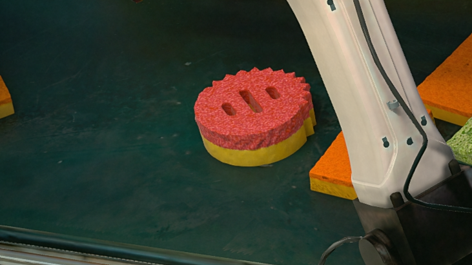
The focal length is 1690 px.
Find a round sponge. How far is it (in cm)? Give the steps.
Position in the image: (265, 118)
Edge pixels: (199, 127), (313, 106)
Size in pixels = √((313 − 199)² + (127 − 106)²) = 116 px
Actual size ≈ 10.4 cm
Distance from the camera = focal length × actual size ÷ size in pixels = 1690 × 10.4 ÷ 116 = 151.5 cm
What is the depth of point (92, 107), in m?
1.601
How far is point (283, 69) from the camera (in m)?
1.606
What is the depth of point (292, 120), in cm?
148.7
